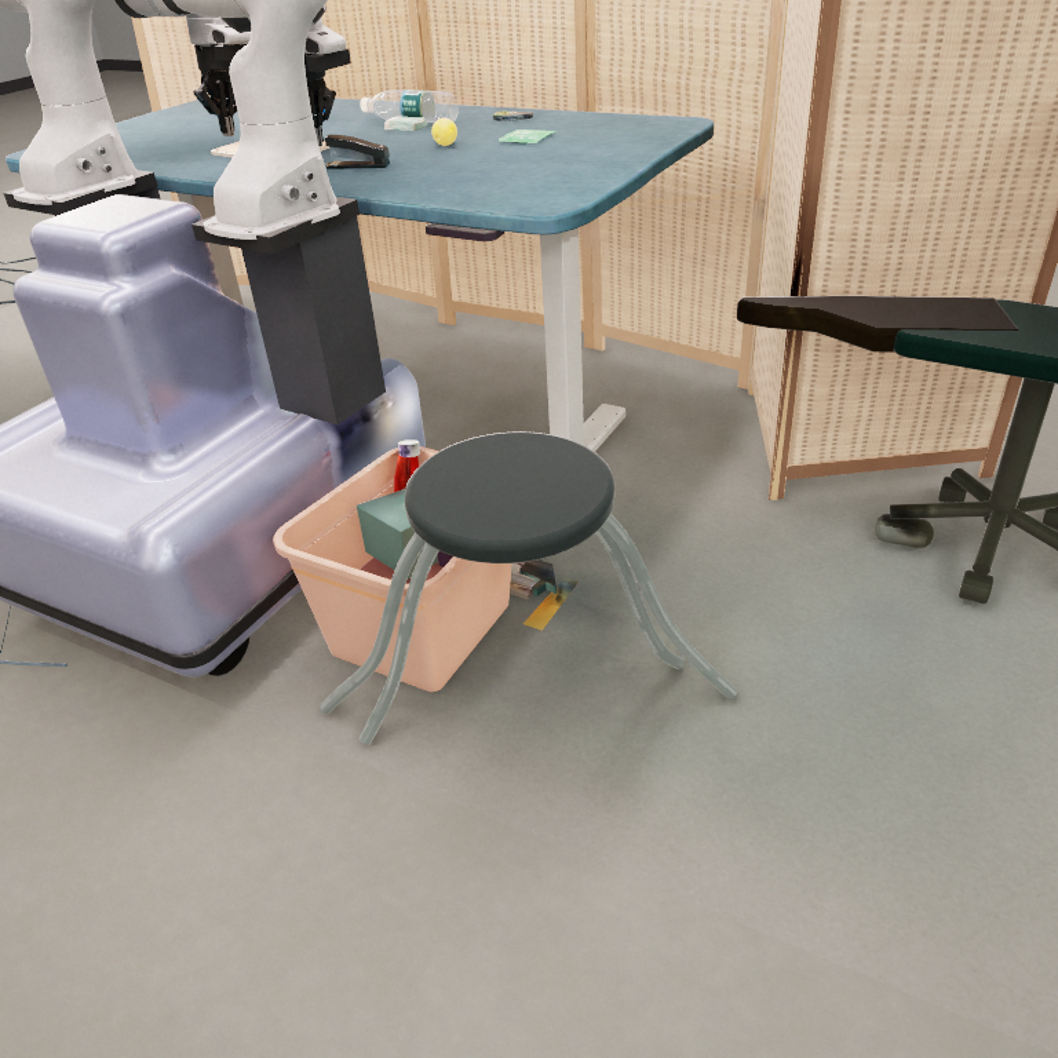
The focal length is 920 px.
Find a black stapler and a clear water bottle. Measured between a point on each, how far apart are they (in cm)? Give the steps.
Black stapler: at (358, 152), depth ≈ 175.1 cm
Clear water bottle: at (440, 106), depth ≈ 199.3 cm
Difference across the image ≈ 23.7 cm
Depth difference = 199.3 − 175.1 = 24.2 cm
Distance = √(difference across the image² + depth difference²) = √(23.7² + 24.2²) = 33.9 cm
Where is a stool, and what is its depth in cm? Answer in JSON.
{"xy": [486, 493], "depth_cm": 128.4}
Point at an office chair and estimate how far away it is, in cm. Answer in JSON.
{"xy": [904, 327], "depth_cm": 162.2}
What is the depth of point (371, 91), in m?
2.621
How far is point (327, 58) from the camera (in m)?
1.698
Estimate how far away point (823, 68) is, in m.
1.547
